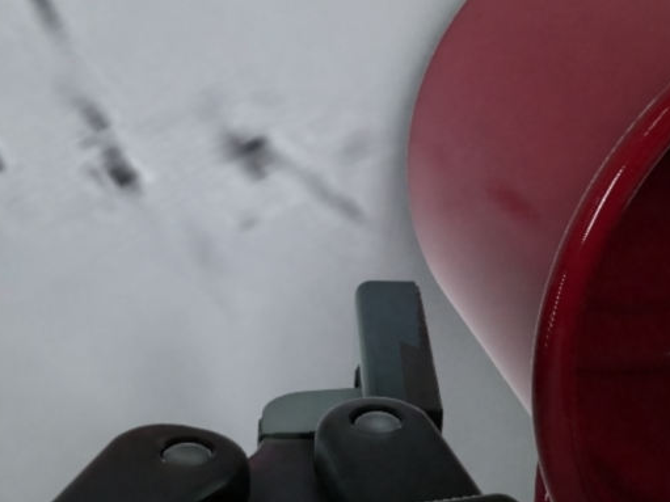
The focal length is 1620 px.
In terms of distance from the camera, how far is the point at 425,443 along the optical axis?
155 mm

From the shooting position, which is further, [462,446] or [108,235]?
[462,446]

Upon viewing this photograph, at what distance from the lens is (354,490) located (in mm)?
148

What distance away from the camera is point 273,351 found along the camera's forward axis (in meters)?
0.290

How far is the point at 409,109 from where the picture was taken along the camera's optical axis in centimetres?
27.8

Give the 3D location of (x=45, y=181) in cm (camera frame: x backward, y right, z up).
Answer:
(-26.9, -4.9, 1.2)

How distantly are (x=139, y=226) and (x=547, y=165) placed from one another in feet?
0.279

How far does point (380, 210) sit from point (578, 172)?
0.079m

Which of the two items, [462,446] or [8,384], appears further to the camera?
[462,446]

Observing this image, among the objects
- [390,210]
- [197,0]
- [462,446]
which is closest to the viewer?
[197,0]

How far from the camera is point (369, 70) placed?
274mm

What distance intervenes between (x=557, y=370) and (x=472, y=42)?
0.075 metres

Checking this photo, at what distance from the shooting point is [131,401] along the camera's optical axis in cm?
28.7

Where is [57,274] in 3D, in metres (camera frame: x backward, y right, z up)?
(-0.276, -0.048, -0.004)

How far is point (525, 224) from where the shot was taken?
219 millimetres

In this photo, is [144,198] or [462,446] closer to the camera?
[144,198]

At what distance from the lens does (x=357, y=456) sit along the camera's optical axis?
0.153 m

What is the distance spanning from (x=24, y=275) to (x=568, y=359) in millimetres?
111

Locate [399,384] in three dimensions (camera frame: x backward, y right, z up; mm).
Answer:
(-173, 7, -14)

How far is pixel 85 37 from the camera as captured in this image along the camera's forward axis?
26.2 centimetres

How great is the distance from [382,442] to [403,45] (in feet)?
0.425

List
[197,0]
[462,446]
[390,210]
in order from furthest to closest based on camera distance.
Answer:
[462,446] > [390,210] > [197,0]

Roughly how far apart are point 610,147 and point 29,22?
103 mm
